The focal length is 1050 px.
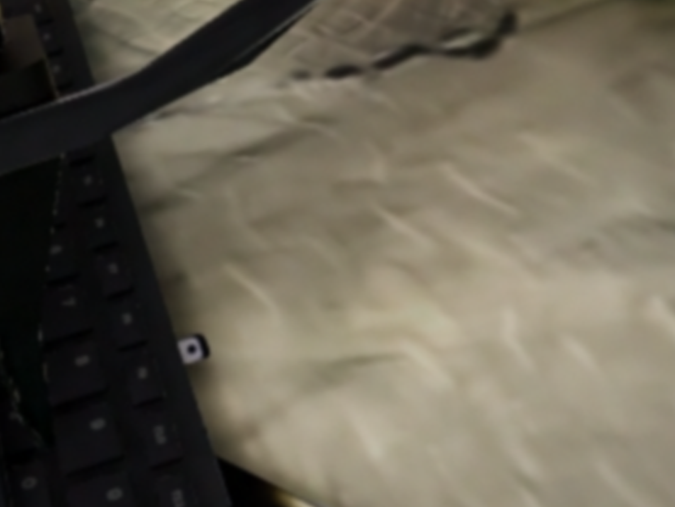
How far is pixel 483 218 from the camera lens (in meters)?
0.32

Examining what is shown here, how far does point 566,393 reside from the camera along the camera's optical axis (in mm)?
279

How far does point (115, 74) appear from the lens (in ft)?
1.18

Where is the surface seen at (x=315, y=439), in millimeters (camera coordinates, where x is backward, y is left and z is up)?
(-272, 6, -48)

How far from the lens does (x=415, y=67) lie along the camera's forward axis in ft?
1.17

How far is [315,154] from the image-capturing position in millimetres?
333

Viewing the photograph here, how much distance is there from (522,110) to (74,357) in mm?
162

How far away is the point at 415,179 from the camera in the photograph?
1.071ft

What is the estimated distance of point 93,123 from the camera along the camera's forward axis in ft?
0.37

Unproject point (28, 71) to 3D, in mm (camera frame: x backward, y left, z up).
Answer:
(-152, 46, 27)

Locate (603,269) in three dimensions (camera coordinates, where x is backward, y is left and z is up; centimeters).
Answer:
(-30.3, -7.2, -0.4)

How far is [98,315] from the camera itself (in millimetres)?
288

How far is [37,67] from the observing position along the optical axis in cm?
15.3
